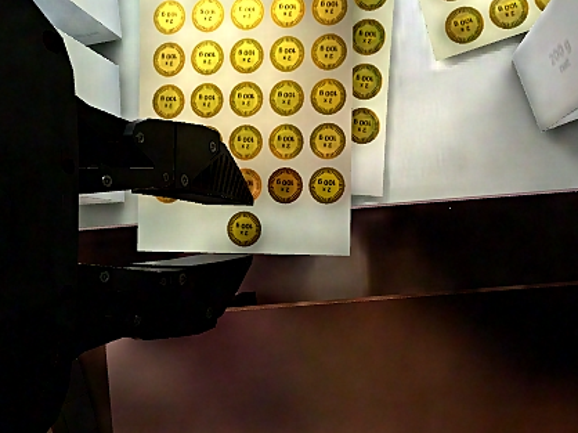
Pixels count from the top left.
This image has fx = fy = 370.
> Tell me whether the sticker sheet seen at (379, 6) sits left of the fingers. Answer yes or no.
No
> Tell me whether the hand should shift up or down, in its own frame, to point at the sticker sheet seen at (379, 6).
up
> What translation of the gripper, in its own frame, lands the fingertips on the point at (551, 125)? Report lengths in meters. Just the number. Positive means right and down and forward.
[+0.17, -0.06, +0.01]
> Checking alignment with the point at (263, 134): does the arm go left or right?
right
